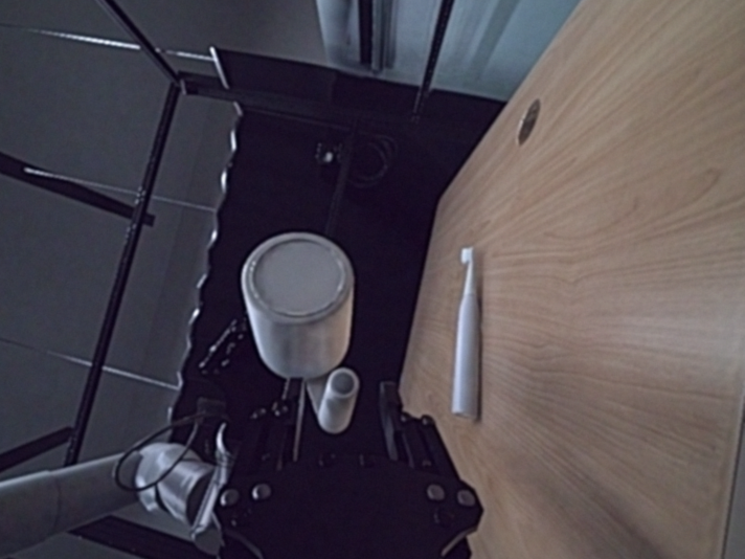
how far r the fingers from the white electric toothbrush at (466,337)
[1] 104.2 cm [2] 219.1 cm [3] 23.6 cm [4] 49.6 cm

3

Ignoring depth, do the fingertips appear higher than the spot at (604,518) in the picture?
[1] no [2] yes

2

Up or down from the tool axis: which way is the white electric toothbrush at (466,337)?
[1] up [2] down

2

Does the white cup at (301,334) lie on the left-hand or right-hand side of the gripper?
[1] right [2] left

2

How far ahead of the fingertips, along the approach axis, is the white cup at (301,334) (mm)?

12 mm

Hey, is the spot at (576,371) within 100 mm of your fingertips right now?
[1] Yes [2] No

2

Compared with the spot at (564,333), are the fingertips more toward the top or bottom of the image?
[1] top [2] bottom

2

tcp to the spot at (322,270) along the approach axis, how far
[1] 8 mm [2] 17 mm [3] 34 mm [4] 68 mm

3

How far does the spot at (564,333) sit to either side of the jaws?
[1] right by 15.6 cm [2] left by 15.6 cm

1

